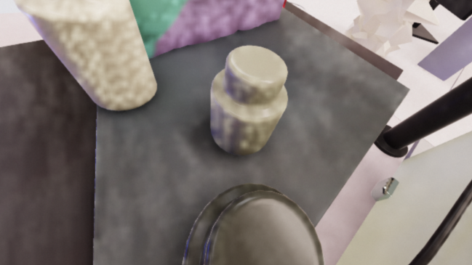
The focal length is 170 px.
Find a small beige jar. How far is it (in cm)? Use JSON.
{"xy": [259, 103], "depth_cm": 5.7}
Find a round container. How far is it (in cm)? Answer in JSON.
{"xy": [276, 254], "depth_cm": 2.9}
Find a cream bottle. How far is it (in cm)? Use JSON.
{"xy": [84, 3], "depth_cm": 4.9}
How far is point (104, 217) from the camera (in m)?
0.057
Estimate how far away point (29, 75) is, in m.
0.101
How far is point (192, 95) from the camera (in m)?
0.095
